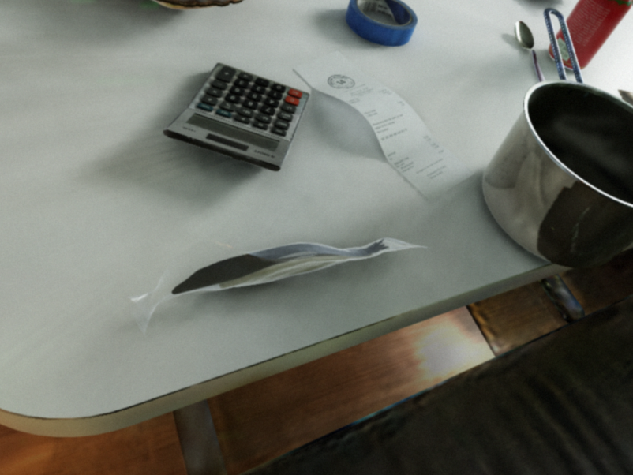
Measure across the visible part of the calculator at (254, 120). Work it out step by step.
Actual size ≈ 10.2 cm
Edges: (191, 98), (295, 134)
Apparent size = sqrt((295 - 191)^2 + (134 - 98)^2) = 110 px
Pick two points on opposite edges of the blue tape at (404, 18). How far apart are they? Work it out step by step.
Actual size ≈ 9.3 cm
Edges: (347, 7), (414, 29)
Apparent size = sqrt((414 - 347)^2 + (29 - 7)^2) = 71 px
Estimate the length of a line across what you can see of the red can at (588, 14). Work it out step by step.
Actual size ≈ 6.6 cm
Edges: (575, 5), (612, 33)
Apparent size = sqrt((612 - 575)^2 + (33 - 5)^2) = 46 px
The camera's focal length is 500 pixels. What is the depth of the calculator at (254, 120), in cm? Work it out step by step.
Depth = focal length * actual size / apparent size = 500 * 10.2 / 110 = 46.4 cm
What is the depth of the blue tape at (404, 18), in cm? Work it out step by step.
Depth = focal length * actual size / apparent size = 500 * 9.3 / 71 = 65.5 cm
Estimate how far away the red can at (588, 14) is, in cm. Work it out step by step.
Depth = focal length * actual size / apparent size = 500 * 6.6 / 46 = 71.7 cm
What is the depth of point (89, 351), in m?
0.32
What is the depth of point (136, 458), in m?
0.91
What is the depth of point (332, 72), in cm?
58.3
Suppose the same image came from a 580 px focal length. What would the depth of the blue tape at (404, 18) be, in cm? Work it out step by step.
Depth = focal length * actual size / apparent size = 580 * 9.3 / 71 = 76.0 cm
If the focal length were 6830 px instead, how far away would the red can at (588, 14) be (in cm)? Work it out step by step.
Depth = focal length * actual size / apparent size = 6830 * 6.6 / 46 = 980.0 cm
